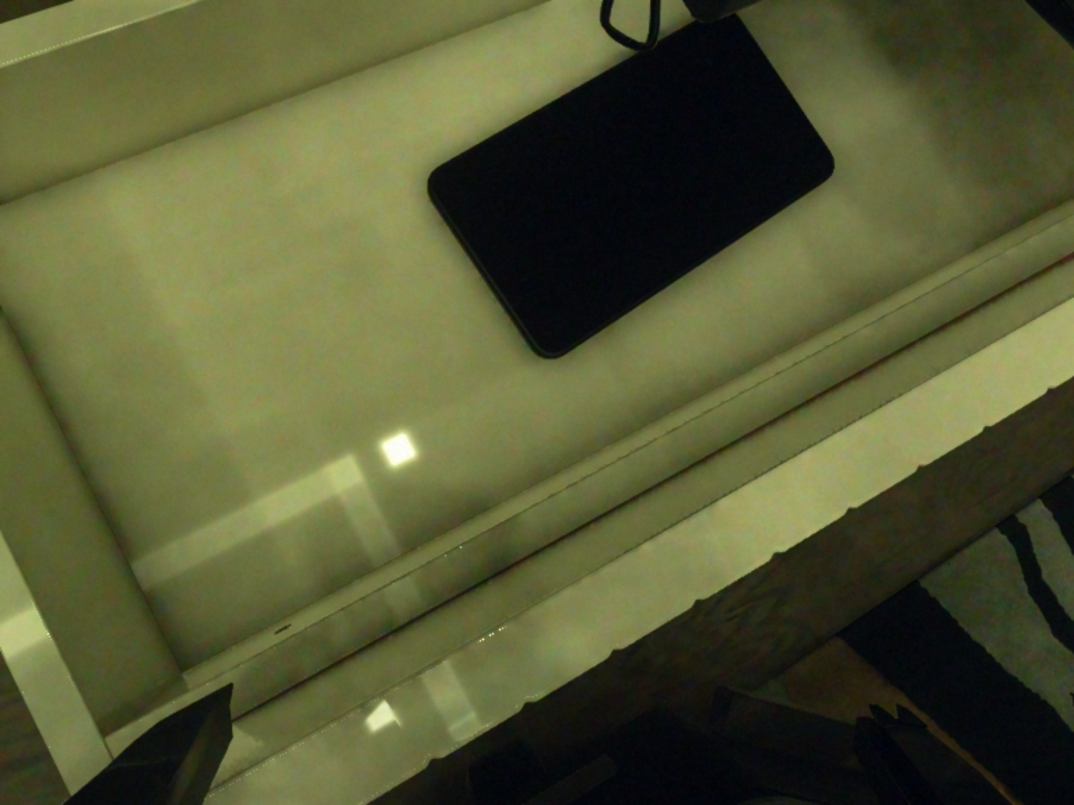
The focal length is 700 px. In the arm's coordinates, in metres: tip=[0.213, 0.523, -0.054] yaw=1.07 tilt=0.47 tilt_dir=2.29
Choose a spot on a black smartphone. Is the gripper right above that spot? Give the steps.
Black smartphone: at (725, 134)
Going straight down, the gripper lands at: (517, 673)
Gap right in the image ≈ 0.102 m
Gap up in the image ≈ 0.181 m
Image right, in the arm's axes = (cos(yaw), sin(yaw)) = (cos(1.07), sin(1.07)) = (0.480, 0.877)
Image up, in the arm's axes = (-sin(yaw), cos(yaw)) = (-0.877, 0.480)
Move = gap right · image right + gap up · image up = 0.102 · (0.480, 0.877) + 0.181 · (-0.877, 0.480) = (-0.110, 0.176) m
Target = tip + move = (0.213, 0.523) + (-0.110, 0.176) = (0.103, 0.699) m
Distance to move = √((-0.110)² + 0.176²) = 0.208 m
Lined up (within 0.02 m)? 0.208 ≥ 0.02, so no
